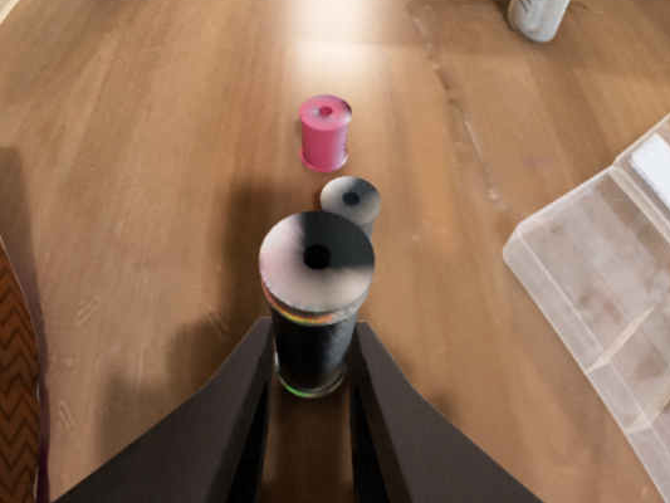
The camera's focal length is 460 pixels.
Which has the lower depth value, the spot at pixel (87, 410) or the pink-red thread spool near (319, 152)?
spot at pixel (87, 410)
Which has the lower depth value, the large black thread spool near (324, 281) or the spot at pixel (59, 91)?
large black thread spool near (324, 281)
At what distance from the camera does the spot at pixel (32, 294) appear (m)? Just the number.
0.14
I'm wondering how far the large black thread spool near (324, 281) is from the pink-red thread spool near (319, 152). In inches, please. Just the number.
4
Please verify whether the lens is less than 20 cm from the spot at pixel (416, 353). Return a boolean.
True
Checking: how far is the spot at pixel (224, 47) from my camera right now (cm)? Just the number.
20
